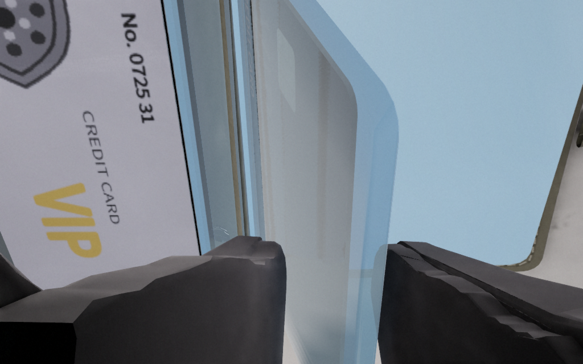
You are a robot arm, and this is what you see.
Prompt: closest to cam between the spot at pixel 7,110 and the spot at pixel 448,252?
Response: The nearer one is the spot at pixel 448,252.

Prompt: Quick one: the spot at pixel 58,330 or the spot at pixel 126,163, which is farther out from the camera?
Response: The spot at pixel 126,163, I'd say.

Prompt: Report the depth value at the spot at pixel 91,209.
Response: 148 millimetres.

Prompt: Estimate the distance between the camera and the spot at pixel 48,74.
Response: Its depth is about 126 millimetres.

Prompt: Please determine how far apart the spot at pixel 7,110 and the spot at pixel 421,347 are.
Response: Estimated: 90 millimetres.

Prompt: Range to the spot at pixel 421,347?
Response: Somewhere near 84 millimetres.

Prompt: Based on this photo, what's the distance between the spot at pixel 58,330 and the spot at pixel 48,74?
Response: Roughly 112 millimetres.

